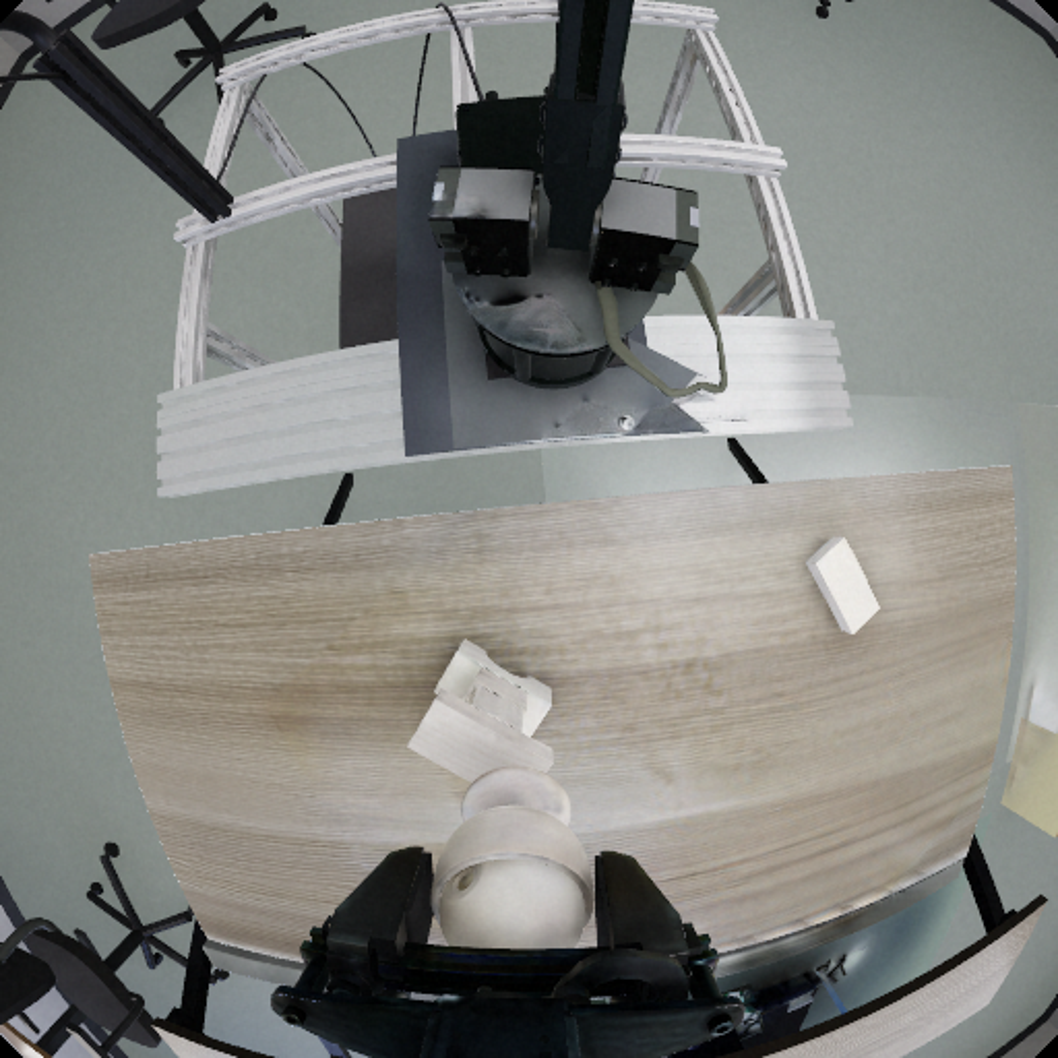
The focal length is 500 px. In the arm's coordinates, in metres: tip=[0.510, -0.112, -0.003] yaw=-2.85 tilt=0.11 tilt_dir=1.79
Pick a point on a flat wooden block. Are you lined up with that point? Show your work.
Flat wooden block: at (480, 747)
Going straight down, the gripper lands at: (513, 868)
Offset right in the image ≈ -0.017 m
Offset up in the image ≈ 0.011 m
Image right, in the arm's axes = (cos(yaw), sin(yaw)) = (cos(-2.85), sin(-2.85)) = (-0.958, -0.287)
Image up, in the arm's axes = (-sin(yaw), cos(yaw)) = (0.287, -0.958)
Move = offset right × image right + offset up × image up = -0.017 × (-0.958, -0.287) + 0.011 × (0.287, -0.958) = (0.019, -0.006) m
Goal = tip + move = (0.510, -0.112) + (0.019, -0.006) = (0.529, -0.118) m
Length of the move = √(0.019² + (-0.006)²) = 0.01992 m
Lined up (within 0.02 m)? 0.01992 < 0.02, so yes
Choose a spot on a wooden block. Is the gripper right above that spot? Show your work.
Wooden block: at (494, 680)
Going straight down, the gripper lands at: (513, 868)
Offset right in the image ≈ -0.015 m
Offset up in the image ≈ 0.022 m
Image right, in the arm's axes = (cos(yaw), sin(yaw)) = (cos(-2.85), sin(-2.85)) = (-0.958, -0.287)
Image up, in the arm's axes = (-sin(yaw), cos(yaw)) = (0.287, -0.958)
Move = offset right × image right + offset up × image up = -0.015 × (-0.958, -0.287) + 0.022 × (0.287, -0.958) = (0.021, -0.017) m
Goal = tip + move = (0.510, -0.112) + (0.021, -0.017) = (0.531, -0.129) m
Length of the move = √(0.021² + (-0.017)²) = 0.027 m
Lined up (within 0.02 m)? 0.027 ≥ 0.02, so no
